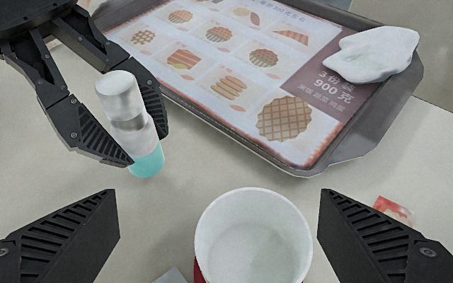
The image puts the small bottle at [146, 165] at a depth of 28.3 cm.
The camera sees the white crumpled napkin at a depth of 37.0 cm.
